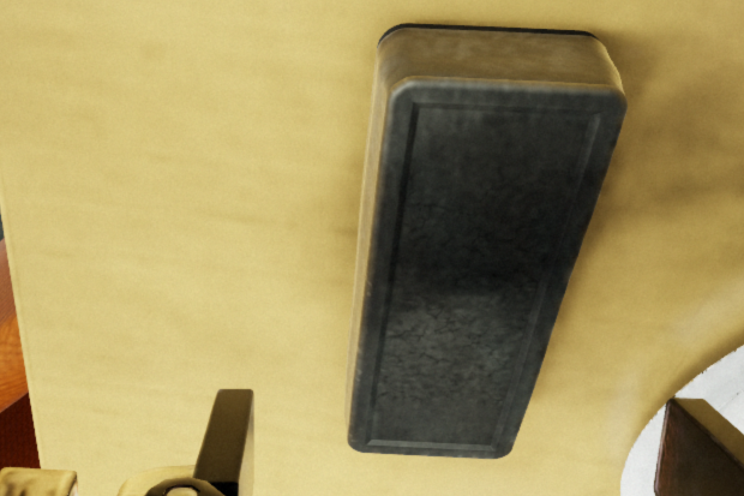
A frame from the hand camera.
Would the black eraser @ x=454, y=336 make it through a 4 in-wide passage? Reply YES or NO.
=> YES.
